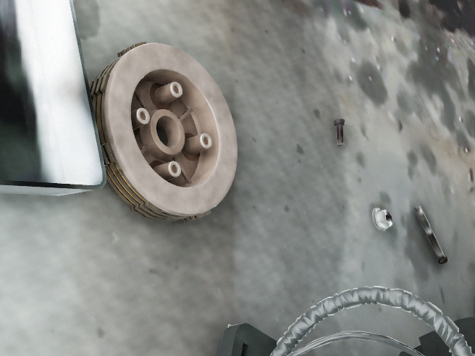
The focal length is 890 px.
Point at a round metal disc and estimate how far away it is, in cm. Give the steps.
Location: (207, 160)
Opposite edges: (151, 43), (181, 222)
Size in the image = sqrt((181 - 151)^2 + (222 - 43)^2) = 181 px
Real size: about 10.6 cm
Distance from the camera = focal length * real size / size in the image = 890 * 10.6 / 181 = 52.1 cm
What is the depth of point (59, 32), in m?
0.479
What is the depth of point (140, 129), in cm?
52.1
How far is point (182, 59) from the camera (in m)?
0.535
